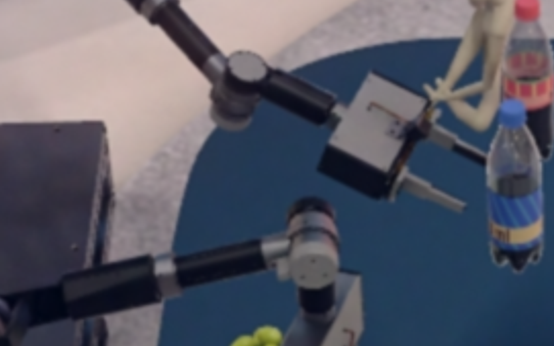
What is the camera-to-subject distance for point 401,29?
490.4 centimetres

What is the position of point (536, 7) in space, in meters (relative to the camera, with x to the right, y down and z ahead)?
(0.310, -0.198, 3.889)

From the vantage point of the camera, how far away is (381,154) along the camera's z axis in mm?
3800

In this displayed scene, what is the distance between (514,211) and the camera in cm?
379.8

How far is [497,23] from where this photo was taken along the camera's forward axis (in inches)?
157.34

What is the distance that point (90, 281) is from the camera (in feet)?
11.107

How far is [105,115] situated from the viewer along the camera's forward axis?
4.798 metres

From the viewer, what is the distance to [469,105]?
409.4 cm

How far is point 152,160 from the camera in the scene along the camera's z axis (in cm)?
469.7
